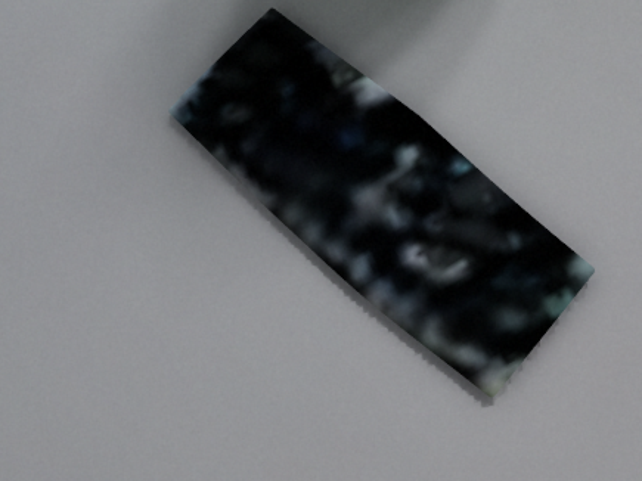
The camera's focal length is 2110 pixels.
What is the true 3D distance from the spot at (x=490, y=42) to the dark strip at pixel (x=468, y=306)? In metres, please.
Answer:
0.066 m
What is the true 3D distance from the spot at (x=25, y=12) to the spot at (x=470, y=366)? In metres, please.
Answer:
0.157 m
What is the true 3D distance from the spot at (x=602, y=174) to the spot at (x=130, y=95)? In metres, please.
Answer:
0.124 m
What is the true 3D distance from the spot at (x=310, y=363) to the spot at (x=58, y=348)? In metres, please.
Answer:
0.067 m
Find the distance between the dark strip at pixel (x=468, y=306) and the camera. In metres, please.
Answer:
0.484 m
